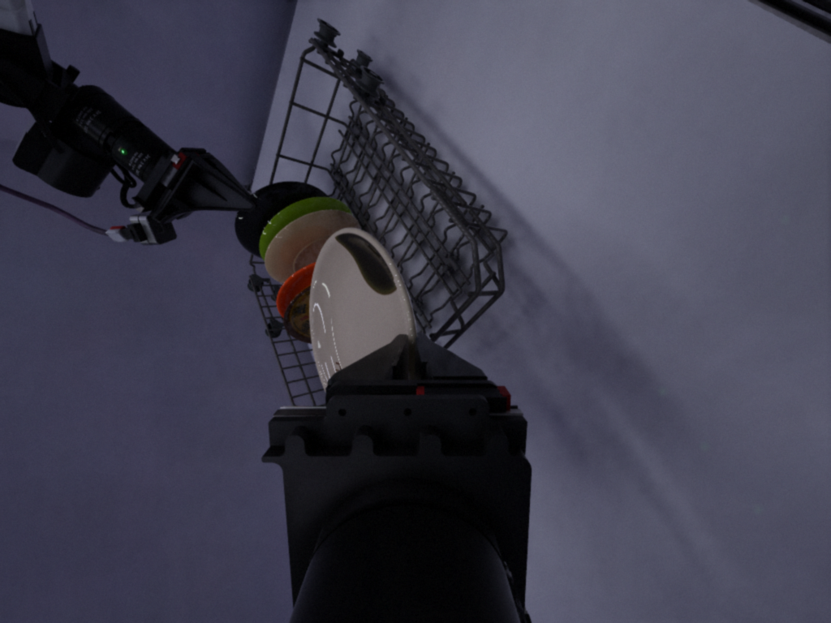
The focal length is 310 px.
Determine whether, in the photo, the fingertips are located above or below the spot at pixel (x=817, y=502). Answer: above
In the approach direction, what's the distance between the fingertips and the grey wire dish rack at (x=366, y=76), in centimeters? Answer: 17.7 centimeters
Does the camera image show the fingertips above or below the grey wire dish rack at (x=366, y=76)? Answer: below
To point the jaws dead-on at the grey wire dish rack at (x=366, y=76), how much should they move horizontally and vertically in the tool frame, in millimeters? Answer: left: 51 millimeters, up: 255 millimeters
